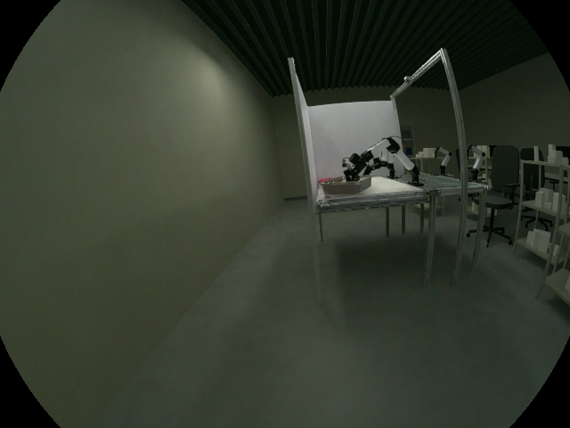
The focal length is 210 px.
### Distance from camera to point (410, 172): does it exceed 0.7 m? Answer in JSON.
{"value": true}

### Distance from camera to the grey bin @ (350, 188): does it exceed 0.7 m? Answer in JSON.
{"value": true}

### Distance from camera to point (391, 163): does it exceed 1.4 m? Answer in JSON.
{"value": true}

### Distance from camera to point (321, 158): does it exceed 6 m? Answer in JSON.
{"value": false}

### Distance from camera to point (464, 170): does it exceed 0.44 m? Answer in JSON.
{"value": true}

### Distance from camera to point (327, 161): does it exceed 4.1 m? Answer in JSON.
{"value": false}

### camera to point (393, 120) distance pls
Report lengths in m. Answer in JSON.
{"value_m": 2.2}

